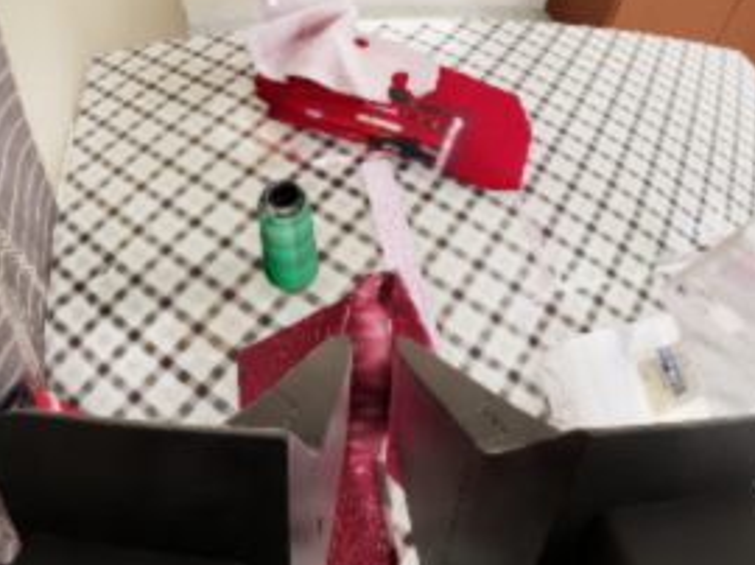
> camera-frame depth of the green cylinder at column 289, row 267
42.1 centimeters.
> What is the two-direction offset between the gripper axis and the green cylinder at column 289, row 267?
Left by 4.3 centimeters, down by 7.8 centimeters.
